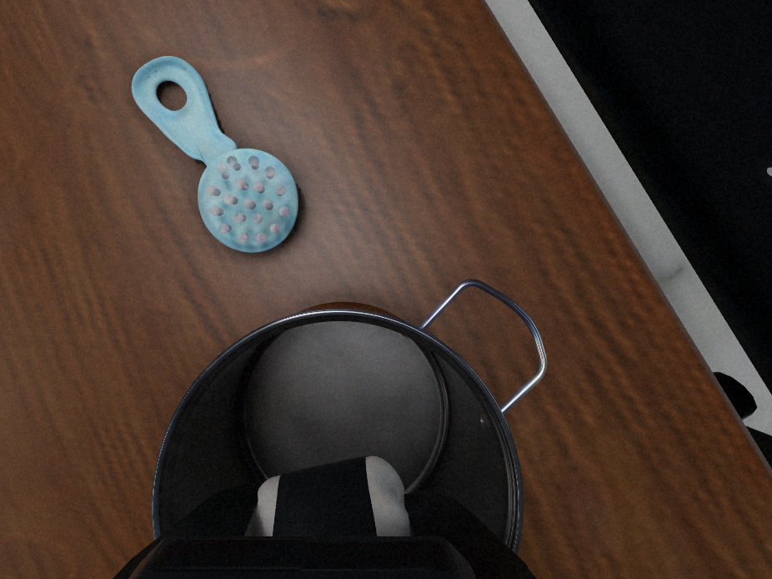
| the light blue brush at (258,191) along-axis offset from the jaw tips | 5 cm |
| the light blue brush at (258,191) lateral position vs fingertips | 3 cm left |
